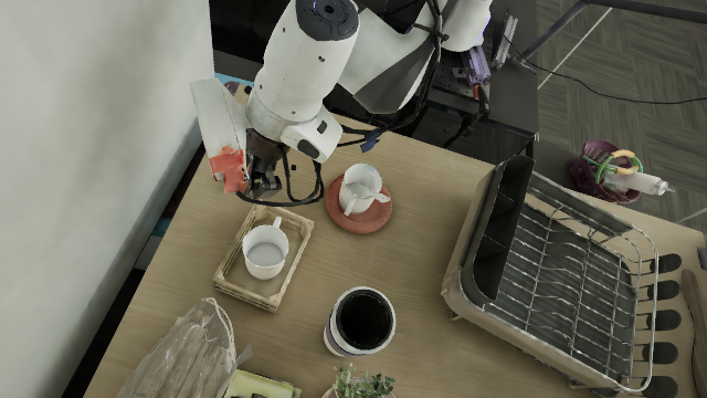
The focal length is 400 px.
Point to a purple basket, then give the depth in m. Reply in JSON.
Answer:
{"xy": [616, 173], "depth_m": 1.127}

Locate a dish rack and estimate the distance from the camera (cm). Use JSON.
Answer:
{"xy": [557, 200], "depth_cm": 81.3}

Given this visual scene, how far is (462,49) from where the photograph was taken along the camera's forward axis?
3.408ft

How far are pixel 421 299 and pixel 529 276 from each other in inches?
8.39

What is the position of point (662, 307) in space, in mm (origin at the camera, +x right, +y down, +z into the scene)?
(664, 234, 855)

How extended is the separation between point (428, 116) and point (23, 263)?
176.9 centimetres

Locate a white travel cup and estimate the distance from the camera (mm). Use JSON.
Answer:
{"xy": [354, 321], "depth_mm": 688}

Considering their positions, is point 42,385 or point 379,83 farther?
point 42,385

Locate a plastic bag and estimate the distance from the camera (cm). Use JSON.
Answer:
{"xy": [181, 357], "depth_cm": 53.6}

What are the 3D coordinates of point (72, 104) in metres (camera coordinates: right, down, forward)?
(-0.324, -0.109, 0.459)

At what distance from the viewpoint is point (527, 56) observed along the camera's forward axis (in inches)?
44.91

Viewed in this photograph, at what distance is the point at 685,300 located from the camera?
874 mm

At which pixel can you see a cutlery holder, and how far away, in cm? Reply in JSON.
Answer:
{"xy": [485, 264], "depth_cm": 69.8}

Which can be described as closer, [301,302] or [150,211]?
[301,302]

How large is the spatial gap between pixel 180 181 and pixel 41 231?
0.438 metres

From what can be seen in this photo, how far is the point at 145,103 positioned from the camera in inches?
24.68

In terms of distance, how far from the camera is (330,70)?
0.423 metres

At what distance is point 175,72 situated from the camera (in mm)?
694

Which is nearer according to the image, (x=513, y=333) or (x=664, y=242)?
(x=513, y=333)

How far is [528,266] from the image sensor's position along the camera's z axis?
78.9 cm

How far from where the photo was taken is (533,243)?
0.815 metres

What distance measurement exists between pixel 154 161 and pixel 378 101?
18.43 inches

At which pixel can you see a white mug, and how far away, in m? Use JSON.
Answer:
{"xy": [365, 170], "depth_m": 0.770}
